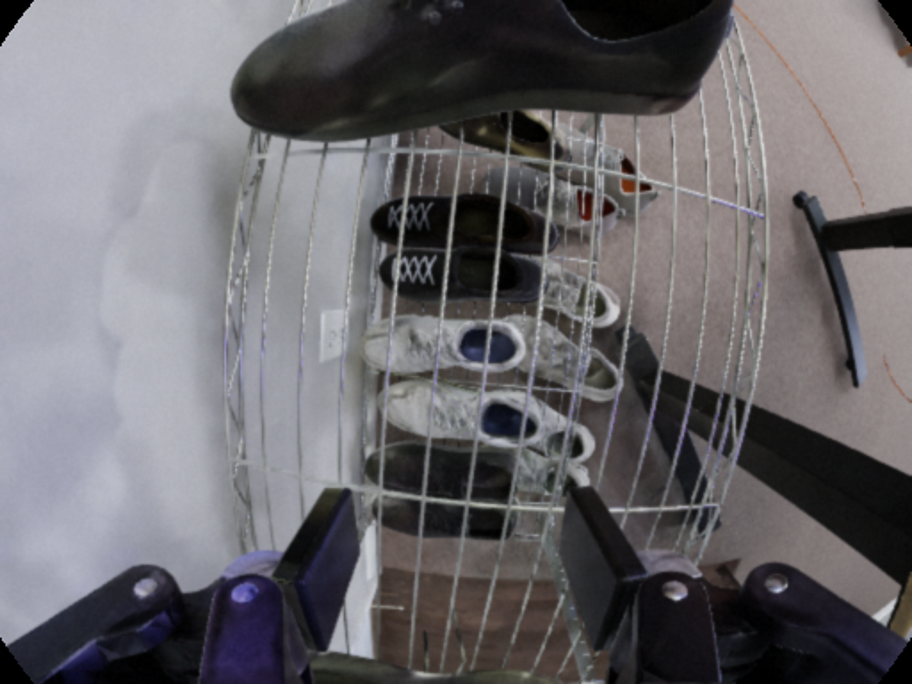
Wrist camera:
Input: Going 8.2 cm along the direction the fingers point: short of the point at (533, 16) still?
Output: No.
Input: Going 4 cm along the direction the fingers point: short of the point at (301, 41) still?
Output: Yes.
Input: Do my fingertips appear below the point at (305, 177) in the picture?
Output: Yes.
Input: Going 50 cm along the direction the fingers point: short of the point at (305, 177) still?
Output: No.
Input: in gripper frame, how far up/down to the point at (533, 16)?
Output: Up by 19.8 cm.
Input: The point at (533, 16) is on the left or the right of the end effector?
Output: Right.
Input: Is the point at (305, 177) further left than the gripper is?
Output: Yes.
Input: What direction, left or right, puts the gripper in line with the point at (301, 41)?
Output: Left.
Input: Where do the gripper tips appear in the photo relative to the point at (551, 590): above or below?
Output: Above.
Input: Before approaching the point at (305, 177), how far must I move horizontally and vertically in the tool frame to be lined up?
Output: Left by 18.2 cm, up by 20.8 cm.
